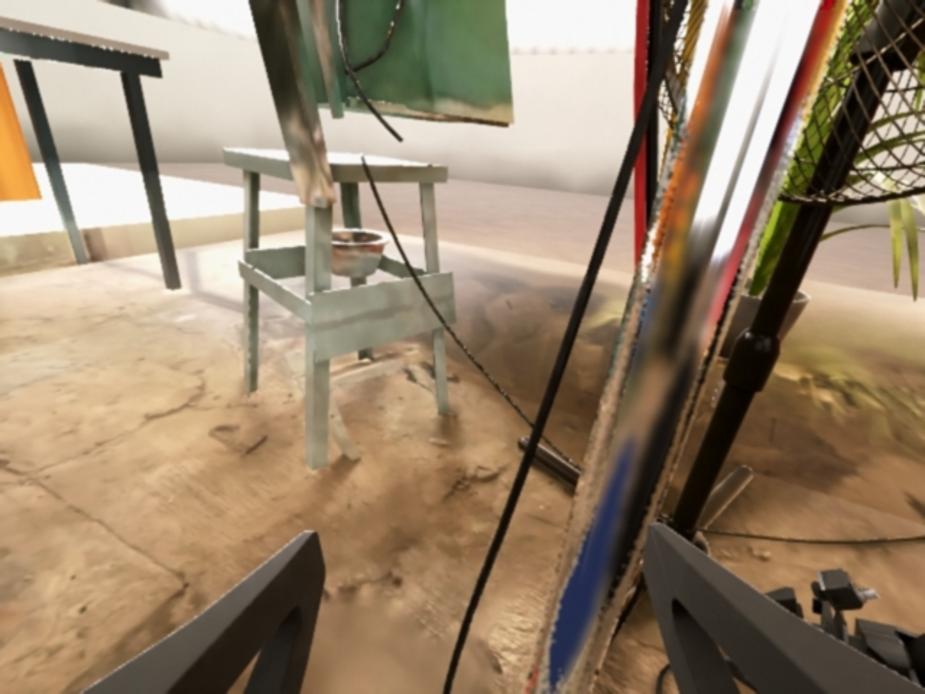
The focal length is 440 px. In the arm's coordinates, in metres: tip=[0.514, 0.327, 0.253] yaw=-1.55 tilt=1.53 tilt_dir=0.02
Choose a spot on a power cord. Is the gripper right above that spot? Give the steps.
Power cord: at (643, 120)
Where the gripper would land: below the picture
Offset right in the picture ≈ 0.067 m
Offset up in the picture ≈ 0.146 m
Picture right, in the arm's axes = (cos(yaw), sin(yaw)) = (cos(-1.55), sin(-1.55)) = (0.021, -1.000)
Picture up, in the arm's axes = (-sin(yaw), cos(yaw)) = (1.000, 0.021)
Move = offset right × picture right + offset up × picture up = 0.067 × (0.021, -1.000) + 0.146 × (1.000, 0.021) = (0.147, -0.064) m
Target = tip + move = (0.514, 0.327) + (0.147, -0.064) = (0.661, 0.263) m
Distance to move = √(0.147² + (-0.064)²) = 0.160 m
Lined up (within 0.02 m)? 0.160 ≥ 0.02, so no
